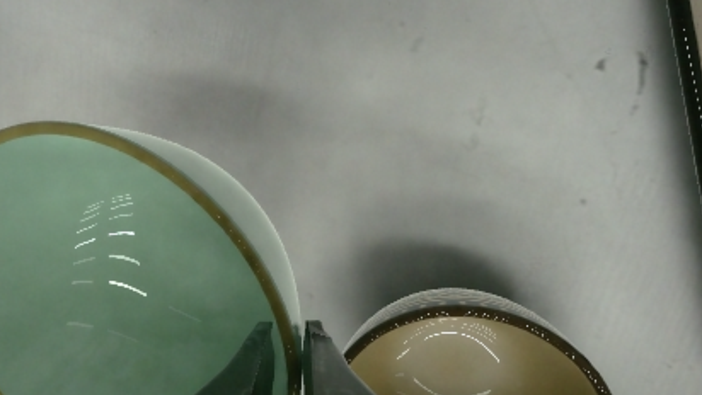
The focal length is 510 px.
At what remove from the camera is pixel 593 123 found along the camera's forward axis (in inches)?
9.32

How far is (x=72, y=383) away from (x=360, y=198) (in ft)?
0.480

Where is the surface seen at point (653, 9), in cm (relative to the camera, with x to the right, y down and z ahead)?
(12.5, -7.9, 22.3)

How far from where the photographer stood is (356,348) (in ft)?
0.673

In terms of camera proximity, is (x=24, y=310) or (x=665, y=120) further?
(x=665, y=120)

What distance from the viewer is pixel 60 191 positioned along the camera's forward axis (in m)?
0.164

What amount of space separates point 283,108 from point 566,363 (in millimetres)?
167

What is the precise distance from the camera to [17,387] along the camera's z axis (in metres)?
0.166

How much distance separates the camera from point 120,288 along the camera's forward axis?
0.626ft

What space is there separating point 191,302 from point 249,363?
0.093 meters

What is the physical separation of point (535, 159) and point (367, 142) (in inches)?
3.04

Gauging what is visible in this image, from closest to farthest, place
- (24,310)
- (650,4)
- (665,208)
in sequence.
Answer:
(24,310)
(650,4)
(665,208)

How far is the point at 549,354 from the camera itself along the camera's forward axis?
0.235 metres

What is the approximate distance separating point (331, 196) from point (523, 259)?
9.6 centimetres

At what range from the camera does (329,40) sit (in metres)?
0.239

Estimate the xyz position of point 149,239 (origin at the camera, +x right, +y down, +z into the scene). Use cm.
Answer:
(-7.7, 1.6, 18.8)

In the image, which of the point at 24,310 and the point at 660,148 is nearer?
the point at 24,310

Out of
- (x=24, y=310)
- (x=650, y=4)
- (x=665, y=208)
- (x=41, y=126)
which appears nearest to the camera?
(x=41, y=126)

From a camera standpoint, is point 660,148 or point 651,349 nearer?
point 660,148

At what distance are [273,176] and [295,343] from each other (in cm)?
14.5

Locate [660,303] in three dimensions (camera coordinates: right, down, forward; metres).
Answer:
(0.140, 0.048, 0.254)

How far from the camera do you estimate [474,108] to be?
0.787ft

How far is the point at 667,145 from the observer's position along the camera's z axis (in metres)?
0.236
